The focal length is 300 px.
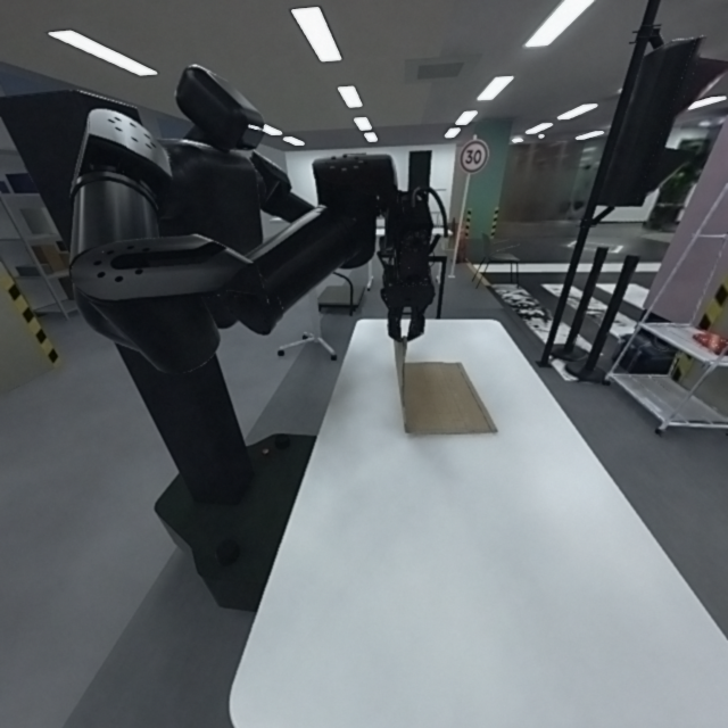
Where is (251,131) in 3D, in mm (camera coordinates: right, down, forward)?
(-208, -431, 560)

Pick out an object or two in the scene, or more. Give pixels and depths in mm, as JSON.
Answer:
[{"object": "rack", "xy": [684, 402], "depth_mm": 1641}, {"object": "brown rectangular sheet", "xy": [435, 387], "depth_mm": 857}]

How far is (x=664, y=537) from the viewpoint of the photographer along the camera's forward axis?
1.26 metres

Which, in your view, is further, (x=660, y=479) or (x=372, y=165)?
(x=660, y=479)

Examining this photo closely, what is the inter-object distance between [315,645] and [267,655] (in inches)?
2.34

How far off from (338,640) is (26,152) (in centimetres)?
99.1

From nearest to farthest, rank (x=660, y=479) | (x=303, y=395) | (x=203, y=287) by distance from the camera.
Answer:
(x=203, y=287)
(x=660, y=479)
(x=303, y=395)

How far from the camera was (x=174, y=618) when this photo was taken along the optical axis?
106.4 cm

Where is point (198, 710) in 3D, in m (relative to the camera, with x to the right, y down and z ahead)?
(-0.478, 0.999, 0.871)

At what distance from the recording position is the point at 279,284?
313 millimetres

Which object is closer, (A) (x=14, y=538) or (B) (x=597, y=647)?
(B) (x=597, y=647)

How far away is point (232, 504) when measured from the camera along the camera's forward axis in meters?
1.08

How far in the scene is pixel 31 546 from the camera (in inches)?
51.14

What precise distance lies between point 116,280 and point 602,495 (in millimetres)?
767

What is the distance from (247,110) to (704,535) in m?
2.13

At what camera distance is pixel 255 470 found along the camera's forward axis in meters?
1.22

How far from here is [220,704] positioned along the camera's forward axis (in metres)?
0.88

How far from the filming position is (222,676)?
93.2cm
